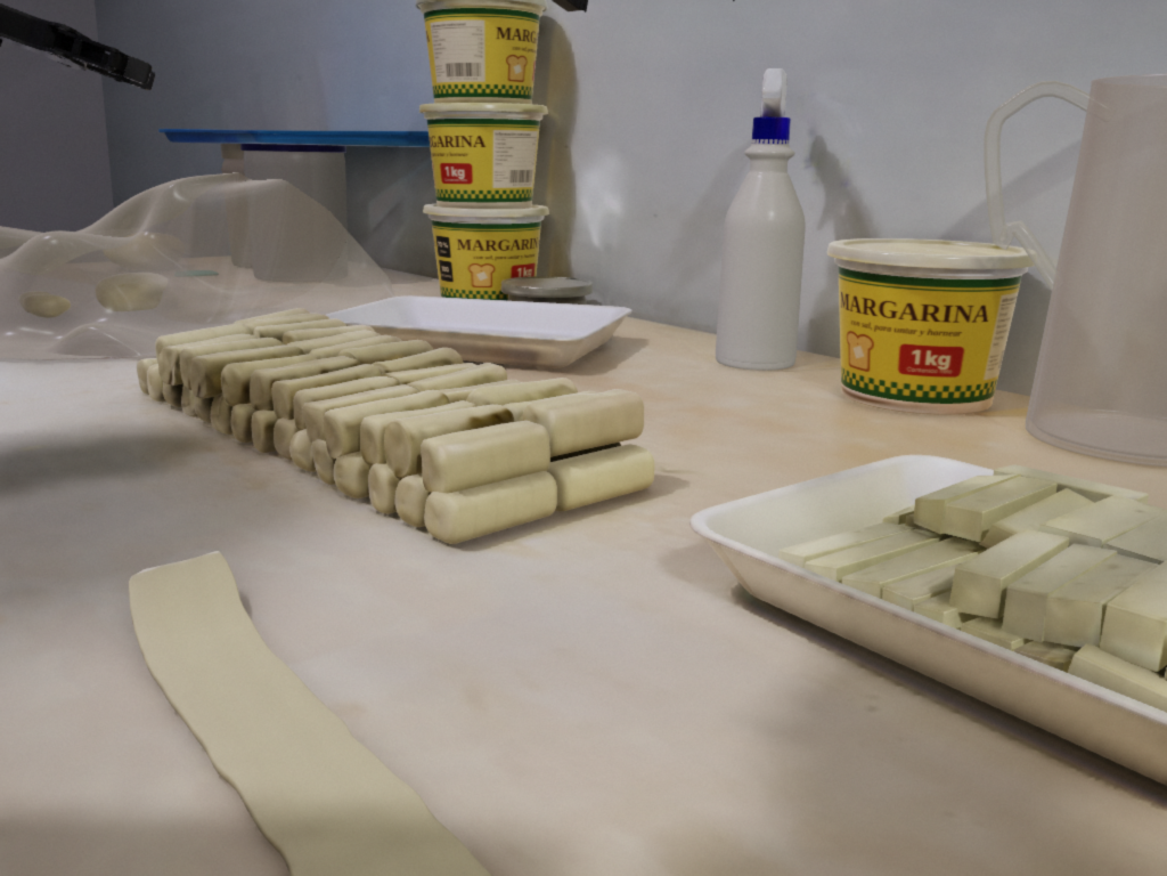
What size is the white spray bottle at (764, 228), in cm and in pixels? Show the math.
True span ≈ 18.2 cm
Opposite edges: (754, 369), (771, 139)
Span in pixels = √((771 - 754)² + (369 - 139)²) = 231 px
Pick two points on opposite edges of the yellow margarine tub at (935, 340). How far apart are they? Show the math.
True span ≈ 11.1 cm
Opposite edges: (840, 334), (1006, 342)
Span in pixels = √((1006 - 840)² + (342 - 334)²) = 166 px
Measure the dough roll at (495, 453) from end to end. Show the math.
True span ≈ 6.3 cm
Opposite edges: (421, 468), (549, 443)
Span in pixels = √((549 - 421)² + (468 - 443)²) = 130 px
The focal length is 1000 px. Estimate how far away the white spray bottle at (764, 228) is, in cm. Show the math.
Distance = focal length × true span / span in pixels = 1000 × 18.2 / 231 = 78.8 cm
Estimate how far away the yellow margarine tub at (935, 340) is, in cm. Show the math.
Distance = focal length × true span / span in pixels = 1000 × 11.1 / 166 = 66.9 cm
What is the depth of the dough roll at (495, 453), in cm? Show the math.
Distance = focal length × true span / span in pixels = 1000 × 6.3 / 130 = 48.5 cm
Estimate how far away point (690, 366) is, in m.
0.833
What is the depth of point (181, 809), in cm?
26.5
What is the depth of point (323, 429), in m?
0.518
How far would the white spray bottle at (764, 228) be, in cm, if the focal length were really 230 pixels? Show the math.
Distance = focal length × true span / span in pixels = 230 × 18.2 / 231 = 18.1 cm
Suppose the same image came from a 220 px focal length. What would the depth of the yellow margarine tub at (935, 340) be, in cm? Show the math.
Distance = focal length × true span / span in pixels = 220 × 11.1 / 166 = 14.7 cm
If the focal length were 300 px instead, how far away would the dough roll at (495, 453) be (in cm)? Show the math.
Distance = focal length × true span / span in pixels = 300 × 6.3 / 130 = 14.5 cm
